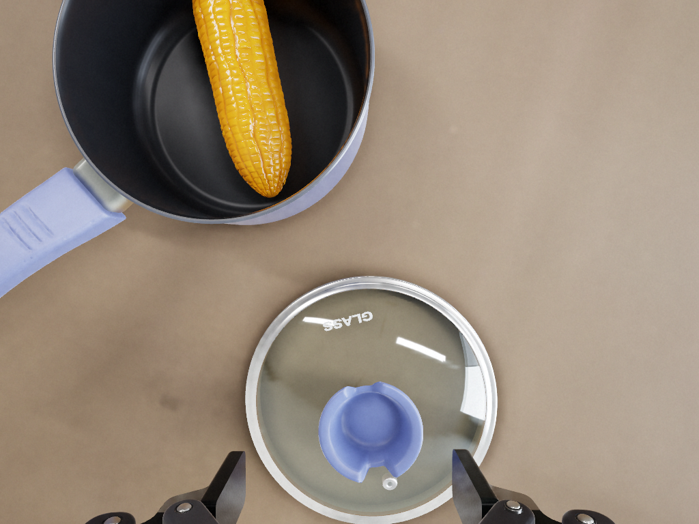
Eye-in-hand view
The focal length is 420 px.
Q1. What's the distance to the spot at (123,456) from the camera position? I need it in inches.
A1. 12.2

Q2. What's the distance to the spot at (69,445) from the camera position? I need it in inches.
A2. 12.2

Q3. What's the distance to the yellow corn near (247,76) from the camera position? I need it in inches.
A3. 10.0

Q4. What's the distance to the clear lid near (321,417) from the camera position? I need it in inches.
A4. 9.4

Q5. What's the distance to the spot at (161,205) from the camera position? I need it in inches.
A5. 9.3

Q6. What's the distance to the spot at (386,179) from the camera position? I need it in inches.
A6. 11.6

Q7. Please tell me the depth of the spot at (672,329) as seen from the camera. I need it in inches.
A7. 11.4

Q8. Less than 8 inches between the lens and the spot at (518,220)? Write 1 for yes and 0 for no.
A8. 0

